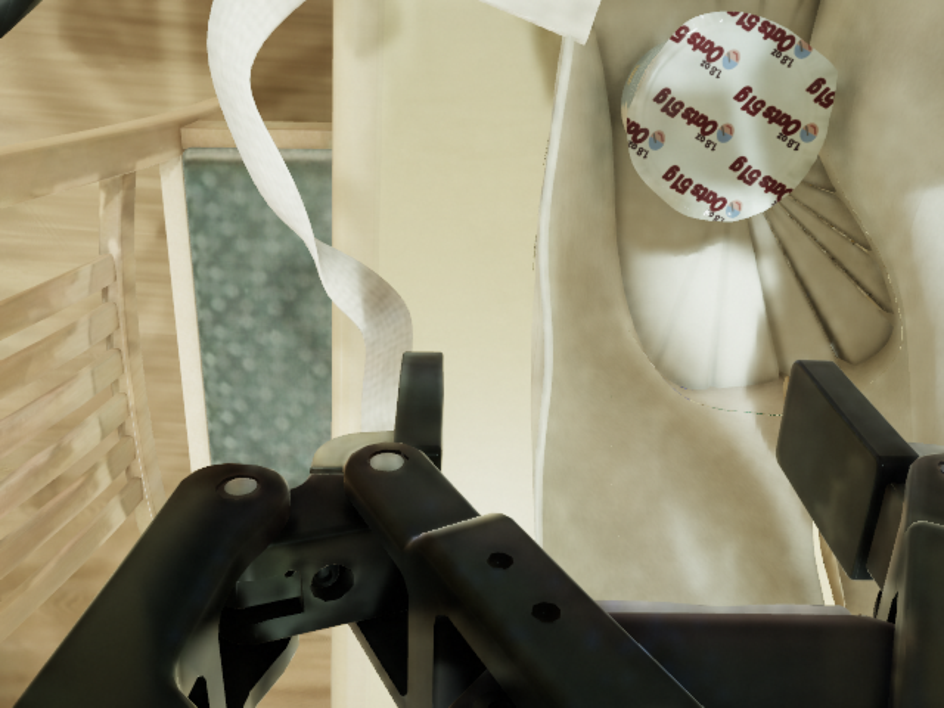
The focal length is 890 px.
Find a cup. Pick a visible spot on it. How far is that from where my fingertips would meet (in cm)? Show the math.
Where the fingertips would meet: at (607, 389), depth ≈ 17.1 cm
Cup: at (764, 129), depth ≈ 43.6 cm
Ahead = object depth - fingertip depth = 43.6 - 17.1 = 26.5 cm
Right of the fingertips ≈ 11.7 cm
Down from the fingertips ≈ -11.7 cm
Straight-line distance = √(ahead² + right² + down²) = √(26.5² + 11.7² + (-11.7)²) = 31.2 cm
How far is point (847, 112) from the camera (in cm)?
43.8
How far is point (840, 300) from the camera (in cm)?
53.5
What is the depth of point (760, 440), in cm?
50.9
